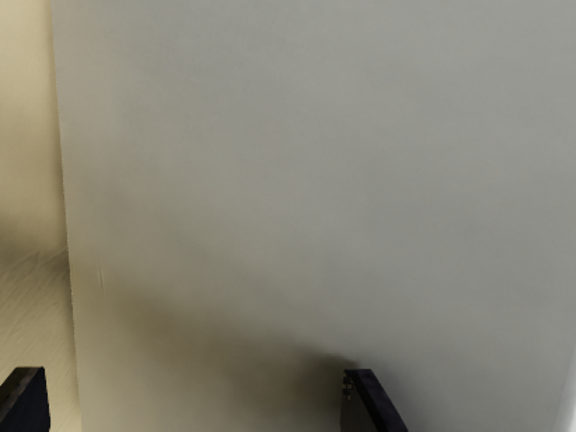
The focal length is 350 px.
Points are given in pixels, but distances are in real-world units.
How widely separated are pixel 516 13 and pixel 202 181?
0.337 feet

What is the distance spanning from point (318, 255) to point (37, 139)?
9.85 inches

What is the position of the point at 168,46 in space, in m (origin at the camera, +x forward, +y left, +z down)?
(0.133, 0.050, -0.070)

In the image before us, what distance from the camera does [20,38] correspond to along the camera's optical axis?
0.696 ft

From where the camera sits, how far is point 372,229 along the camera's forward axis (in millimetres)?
101

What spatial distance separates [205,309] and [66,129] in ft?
0.515

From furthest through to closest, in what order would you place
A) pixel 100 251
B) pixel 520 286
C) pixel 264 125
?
pixel 100 251
pixel 264 125
pixel 520 286

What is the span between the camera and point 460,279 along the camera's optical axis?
0.300 ft

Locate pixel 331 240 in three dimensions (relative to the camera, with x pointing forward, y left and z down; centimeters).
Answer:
(10.8, -1.1, 0.6)

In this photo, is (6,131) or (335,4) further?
(6,131)

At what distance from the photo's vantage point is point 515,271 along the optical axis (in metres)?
0.085

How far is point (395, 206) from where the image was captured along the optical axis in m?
0.096

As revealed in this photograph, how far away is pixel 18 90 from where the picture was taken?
0.719ft

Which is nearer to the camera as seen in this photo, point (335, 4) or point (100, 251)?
point (335, 4)

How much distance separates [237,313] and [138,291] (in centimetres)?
7.7

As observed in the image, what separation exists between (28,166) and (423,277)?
27.8cm

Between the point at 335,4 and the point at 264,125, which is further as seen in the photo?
the point at 264,125

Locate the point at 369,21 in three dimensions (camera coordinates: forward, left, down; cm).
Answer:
(8.9, -1.9, -4.9)

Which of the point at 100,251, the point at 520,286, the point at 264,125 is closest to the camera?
the point at 520,286

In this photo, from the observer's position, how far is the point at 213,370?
0.155m

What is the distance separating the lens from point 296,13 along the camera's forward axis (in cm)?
9.9

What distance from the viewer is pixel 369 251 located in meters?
0.102

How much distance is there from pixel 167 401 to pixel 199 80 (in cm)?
16.2
